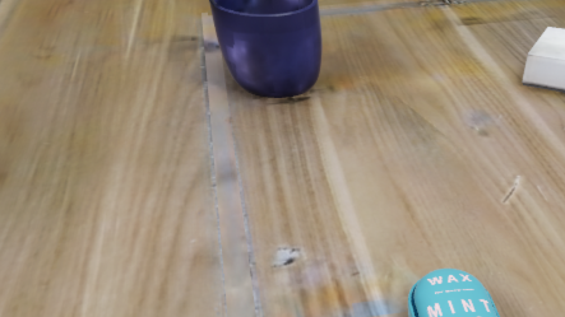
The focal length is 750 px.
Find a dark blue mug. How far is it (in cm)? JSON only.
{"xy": [285, 59], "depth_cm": 63.8}
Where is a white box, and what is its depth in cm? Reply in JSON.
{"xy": [560, 57], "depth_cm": 63.9}
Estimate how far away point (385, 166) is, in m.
0.567
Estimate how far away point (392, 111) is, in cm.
63.9
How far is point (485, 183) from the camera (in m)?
0.542
